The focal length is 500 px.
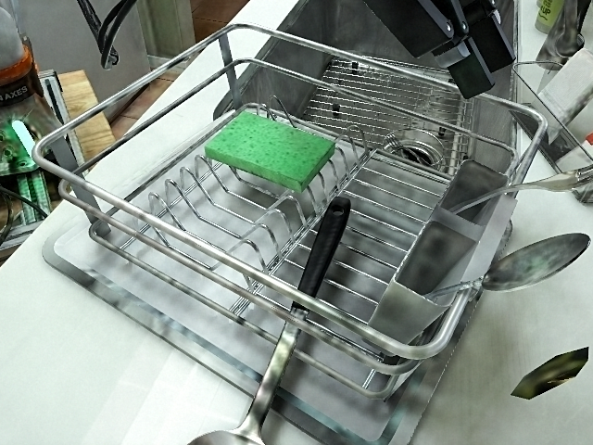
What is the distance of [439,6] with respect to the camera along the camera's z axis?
1.062ft

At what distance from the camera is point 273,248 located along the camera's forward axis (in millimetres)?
523

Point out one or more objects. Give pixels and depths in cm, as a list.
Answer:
- green sponge (296, 148): 52.0 cm
- wire grid (336, 108): 110.5 cm
- white sponge (575, 77): 62.2 cm
- spoon (511, 269): 31.0 cm
- metal dish rack (404, 367): 33.8 cm
- steel fork (565, 179): 37.2 cm

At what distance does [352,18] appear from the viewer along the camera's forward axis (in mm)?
1217

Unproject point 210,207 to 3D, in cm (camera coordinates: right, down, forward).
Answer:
(-9.7, -1.7, 56.5)

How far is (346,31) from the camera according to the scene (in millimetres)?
1238

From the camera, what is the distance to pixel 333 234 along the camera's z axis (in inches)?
18.62

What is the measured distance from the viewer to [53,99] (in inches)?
40.73

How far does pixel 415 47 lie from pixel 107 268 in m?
0.362

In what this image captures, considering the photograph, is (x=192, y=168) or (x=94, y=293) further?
(x=192, y=168)

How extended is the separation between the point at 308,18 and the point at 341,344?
85.4 centimetres

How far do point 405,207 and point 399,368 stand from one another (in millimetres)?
266

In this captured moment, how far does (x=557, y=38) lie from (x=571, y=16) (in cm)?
5.5

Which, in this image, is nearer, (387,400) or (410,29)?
(410,29)

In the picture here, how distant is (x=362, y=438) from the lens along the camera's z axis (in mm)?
389

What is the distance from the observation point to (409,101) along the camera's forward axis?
117.7 cm

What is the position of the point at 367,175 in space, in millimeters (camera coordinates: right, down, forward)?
(87, -57, 608)
